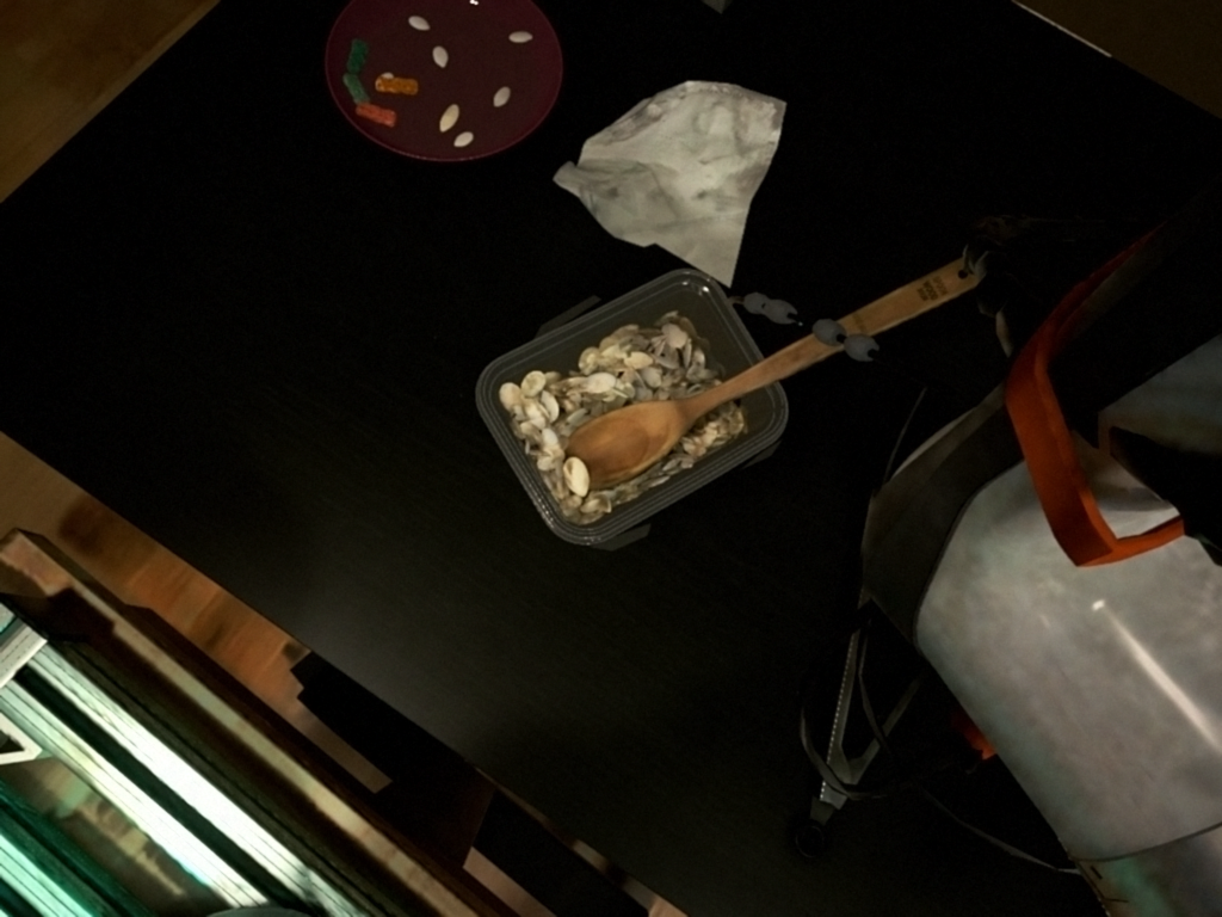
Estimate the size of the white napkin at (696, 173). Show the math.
Real size ≈ 14.0 cm
Edges: (590, 138), (754, 193)
Size in the image = √((754 − 590)² + (193 − 138)²) = 173 px
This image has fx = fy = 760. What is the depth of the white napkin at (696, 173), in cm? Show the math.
Depth = focal length × real size ÷ size in the image = 760 × 14.0 ÷ 173 = 61.5 cm
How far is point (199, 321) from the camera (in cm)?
55.3
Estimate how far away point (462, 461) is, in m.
0.542
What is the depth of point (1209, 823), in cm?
16.4
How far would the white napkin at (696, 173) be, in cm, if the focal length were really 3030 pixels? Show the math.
Depth = focal length × real size ÷ size in the image = 3030 × 14.0 ÷ 173 = 245.2 cm
